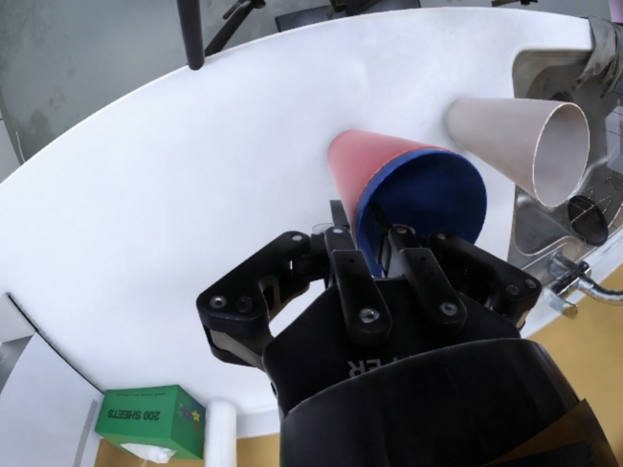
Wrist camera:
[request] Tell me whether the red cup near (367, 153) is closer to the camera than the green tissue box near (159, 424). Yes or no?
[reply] Yes
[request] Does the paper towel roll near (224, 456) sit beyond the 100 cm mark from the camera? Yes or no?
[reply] No
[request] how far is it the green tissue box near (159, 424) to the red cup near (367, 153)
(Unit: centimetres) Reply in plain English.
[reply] In the real scene, the green tissue box near (159, 424) and the red cup near (367, 153) are separated by 54.1 cm, point to point.
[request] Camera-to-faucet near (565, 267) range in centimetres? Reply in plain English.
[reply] The distance from the camera to the faucet near (565, 267) is 45.2 cm.
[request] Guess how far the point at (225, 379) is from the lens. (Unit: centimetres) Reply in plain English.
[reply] Relative to the camera, the point at (225, 379) sits at a depth of 47.1 cm.
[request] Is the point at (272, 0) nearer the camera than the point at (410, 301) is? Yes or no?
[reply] No
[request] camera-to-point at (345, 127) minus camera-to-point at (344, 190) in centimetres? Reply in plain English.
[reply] From the viewpoint, the point at (345, 127) is farther than the point at (344, 190) by approximately 9.7 cm.
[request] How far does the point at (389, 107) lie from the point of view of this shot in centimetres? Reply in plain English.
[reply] The point at (389, 107) lies at roughly 28.3 cm from the camera.
